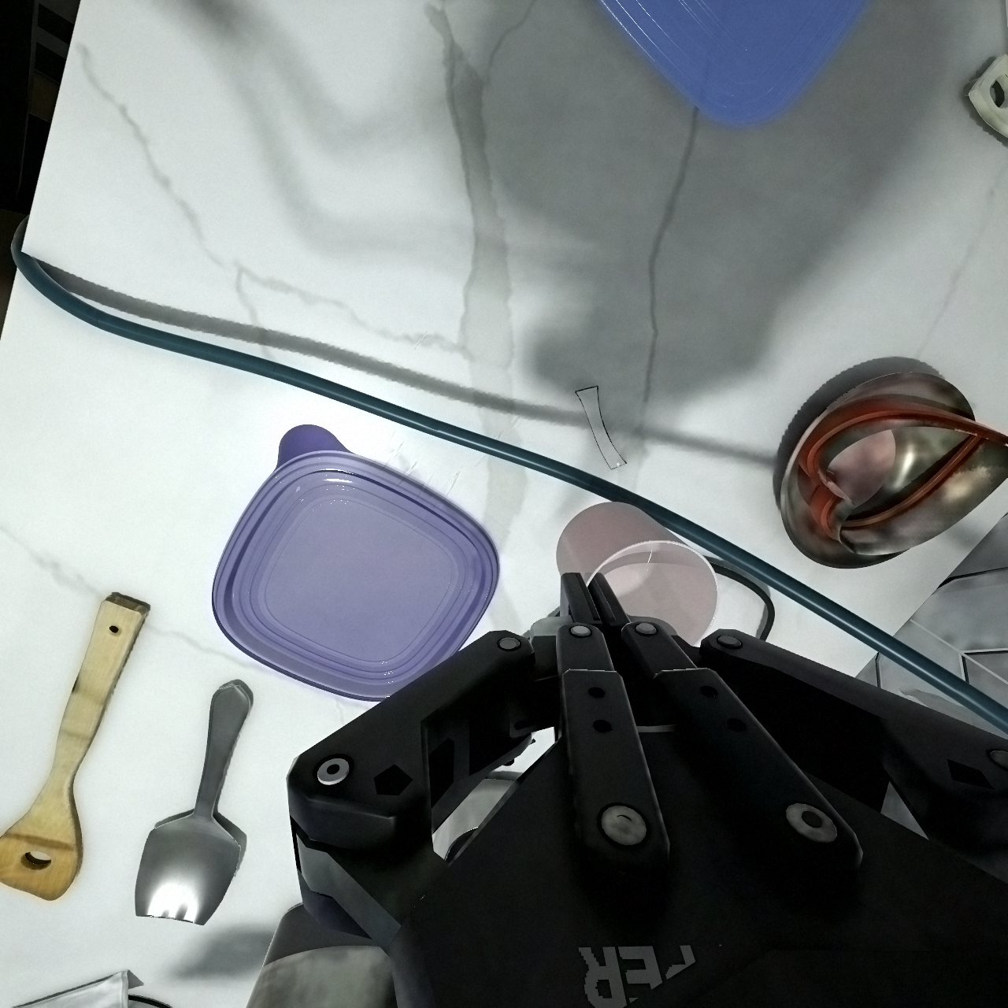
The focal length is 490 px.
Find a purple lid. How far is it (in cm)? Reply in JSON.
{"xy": [339, 596], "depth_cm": 33.5}
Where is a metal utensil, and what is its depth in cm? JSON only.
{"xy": [174, 865], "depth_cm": 40.3}
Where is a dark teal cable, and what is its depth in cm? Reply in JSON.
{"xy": [122, 327], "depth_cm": 23.7}
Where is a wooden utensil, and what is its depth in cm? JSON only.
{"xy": [53, 801], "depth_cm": 36.7}
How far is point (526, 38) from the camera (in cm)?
23.9
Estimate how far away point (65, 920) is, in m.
0.420
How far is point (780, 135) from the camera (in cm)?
26.6
